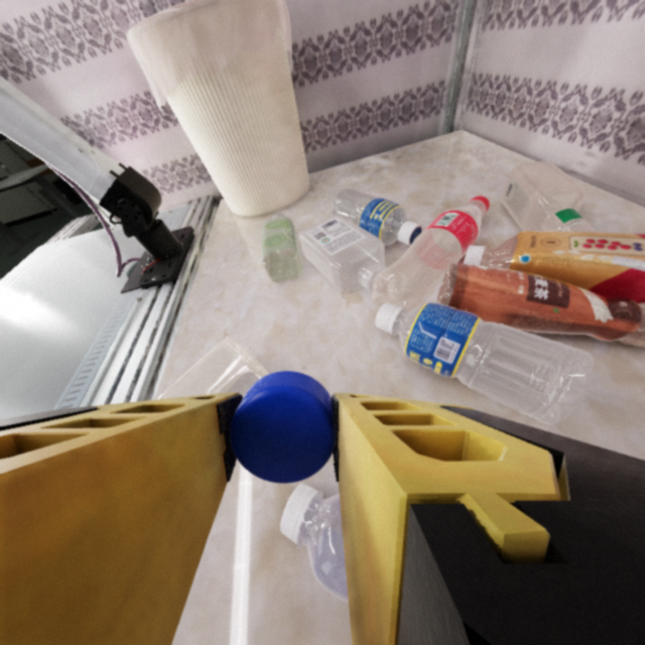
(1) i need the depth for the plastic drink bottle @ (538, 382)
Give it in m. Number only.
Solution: 0.164
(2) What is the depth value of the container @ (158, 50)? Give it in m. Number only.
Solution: 0.345
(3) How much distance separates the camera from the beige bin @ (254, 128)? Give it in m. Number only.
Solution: 0.427
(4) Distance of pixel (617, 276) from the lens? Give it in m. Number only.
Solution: 0.207
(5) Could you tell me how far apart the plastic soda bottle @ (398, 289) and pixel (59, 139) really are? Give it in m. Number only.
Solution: 0.517
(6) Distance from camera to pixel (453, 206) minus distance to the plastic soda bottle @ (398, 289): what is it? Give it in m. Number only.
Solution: 0.171
